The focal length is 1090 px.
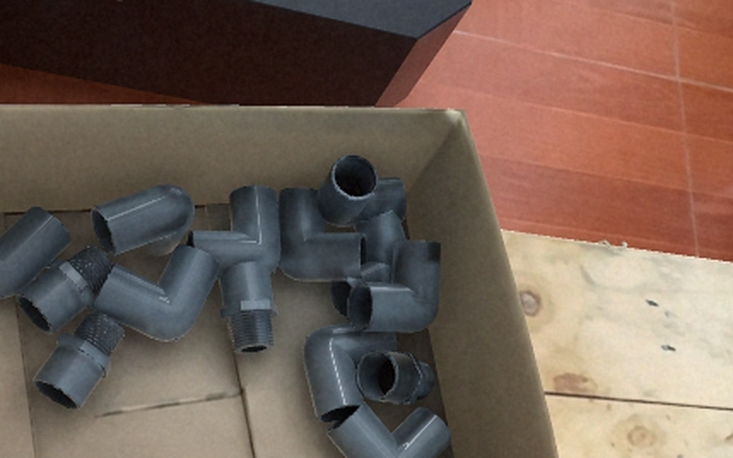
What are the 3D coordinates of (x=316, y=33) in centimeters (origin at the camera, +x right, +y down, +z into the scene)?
(-5.0, -19.9, 112.4)

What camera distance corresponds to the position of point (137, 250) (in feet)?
1.878

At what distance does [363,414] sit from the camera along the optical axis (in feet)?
1.778

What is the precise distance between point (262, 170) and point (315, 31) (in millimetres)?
584

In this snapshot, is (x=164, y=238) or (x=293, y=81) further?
(x=293, y=81)

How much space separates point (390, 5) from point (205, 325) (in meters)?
0.637

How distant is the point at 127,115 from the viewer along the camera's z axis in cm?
48.7

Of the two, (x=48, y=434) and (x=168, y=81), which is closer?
(x=48, y=434)

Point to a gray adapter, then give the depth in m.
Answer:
(371,381), 0.560 m

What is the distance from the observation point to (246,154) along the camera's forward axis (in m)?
0.543

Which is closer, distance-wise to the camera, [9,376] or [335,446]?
[9,376]

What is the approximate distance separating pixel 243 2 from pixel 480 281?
0.623 metres

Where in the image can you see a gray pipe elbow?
(195, 269)

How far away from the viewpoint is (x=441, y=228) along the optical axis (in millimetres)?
576

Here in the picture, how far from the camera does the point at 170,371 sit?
0.553 meters

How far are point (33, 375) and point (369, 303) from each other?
0.553 feet

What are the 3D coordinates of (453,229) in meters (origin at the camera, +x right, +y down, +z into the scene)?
(0.045, 0.000, 0.562)

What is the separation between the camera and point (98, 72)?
1.209 metres

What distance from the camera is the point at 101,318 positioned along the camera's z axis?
52.7 cm
